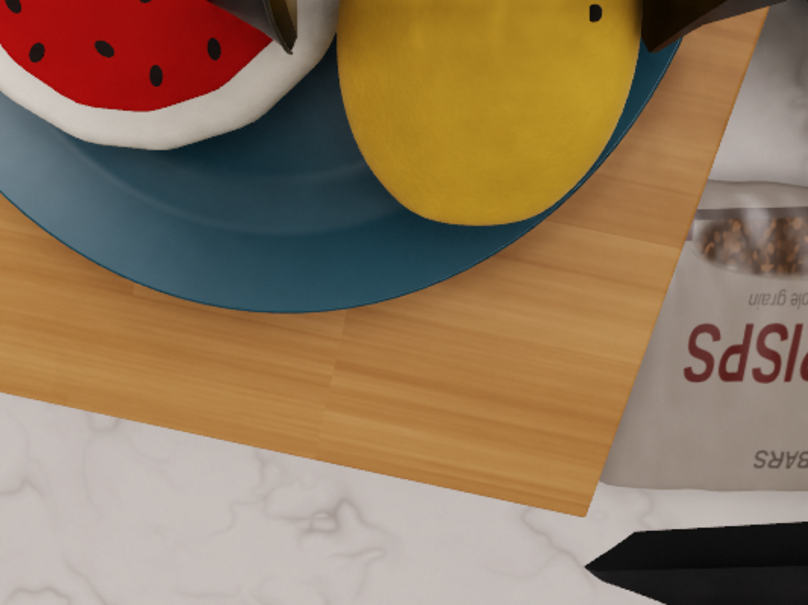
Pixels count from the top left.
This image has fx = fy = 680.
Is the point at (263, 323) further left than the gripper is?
Yes.
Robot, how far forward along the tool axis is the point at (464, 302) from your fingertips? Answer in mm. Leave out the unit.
43
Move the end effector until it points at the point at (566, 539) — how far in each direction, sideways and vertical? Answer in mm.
right: 98; down: 246
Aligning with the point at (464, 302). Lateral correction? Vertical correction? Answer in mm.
right: 10; down: 84
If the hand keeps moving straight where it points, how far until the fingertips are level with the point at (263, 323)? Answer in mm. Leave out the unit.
46
